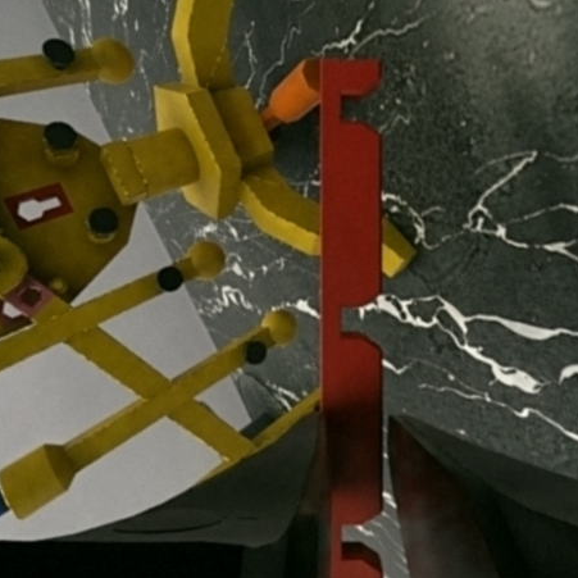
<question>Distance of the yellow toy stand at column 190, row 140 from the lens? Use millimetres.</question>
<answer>~180 mm</answer>
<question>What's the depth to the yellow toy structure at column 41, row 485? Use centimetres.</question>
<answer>~16.2 cm</answer>
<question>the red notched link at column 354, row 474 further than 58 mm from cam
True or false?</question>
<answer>True</answer>
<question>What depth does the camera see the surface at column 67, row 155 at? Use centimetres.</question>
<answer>~16.7 cm</answer>
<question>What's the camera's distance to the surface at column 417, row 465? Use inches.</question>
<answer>~2.8 in</answer>
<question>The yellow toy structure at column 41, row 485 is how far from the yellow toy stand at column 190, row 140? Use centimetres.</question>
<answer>~14.4 cm</answer>
